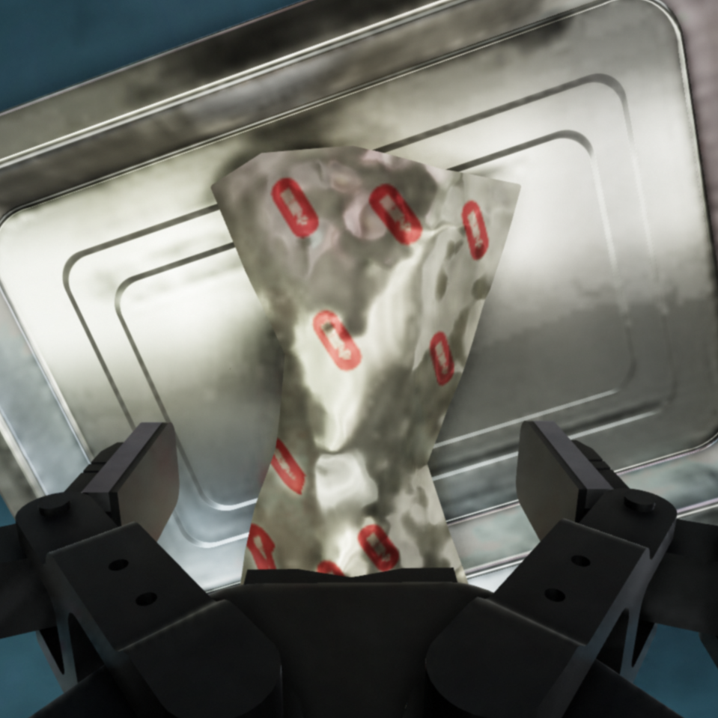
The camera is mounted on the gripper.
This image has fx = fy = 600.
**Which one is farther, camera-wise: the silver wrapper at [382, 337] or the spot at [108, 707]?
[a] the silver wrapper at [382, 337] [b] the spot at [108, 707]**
a

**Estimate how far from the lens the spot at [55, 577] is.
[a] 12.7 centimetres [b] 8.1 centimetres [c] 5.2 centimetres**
b

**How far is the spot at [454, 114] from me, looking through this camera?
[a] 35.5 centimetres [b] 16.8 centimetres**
b

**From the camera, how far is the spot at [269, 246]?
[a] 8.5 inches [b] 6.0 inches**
b

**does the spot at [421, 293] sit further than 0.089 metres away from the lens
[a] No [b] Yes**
b

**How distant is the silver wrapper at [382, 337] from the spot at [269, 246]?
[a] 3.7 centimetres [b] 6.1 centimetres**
a

